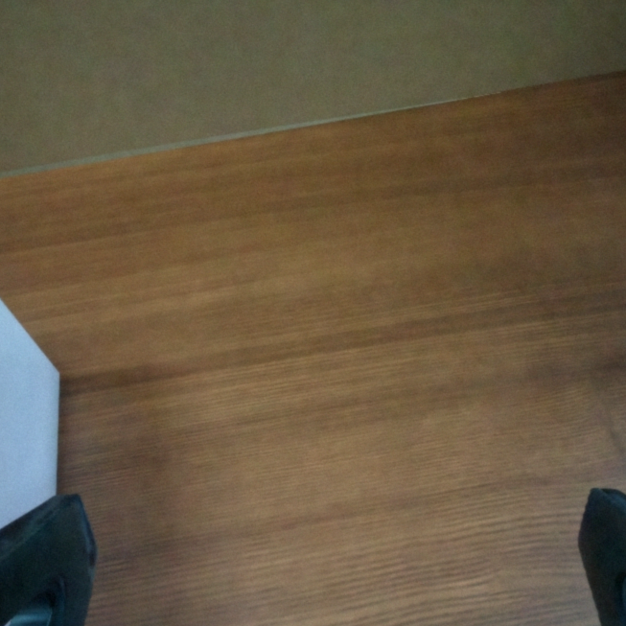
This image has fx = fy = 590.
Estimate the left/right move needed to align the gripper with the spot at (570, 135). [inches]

6.6 to the right

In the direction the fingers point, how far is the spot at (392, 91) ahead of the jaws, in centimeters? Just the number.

44.4

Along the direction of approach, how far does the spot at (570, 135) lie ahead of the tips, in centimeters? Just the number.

40.0

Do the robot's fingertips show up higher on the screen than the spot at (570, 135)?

no

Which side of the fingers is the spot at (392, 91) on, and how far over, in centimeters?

3.5 to the right

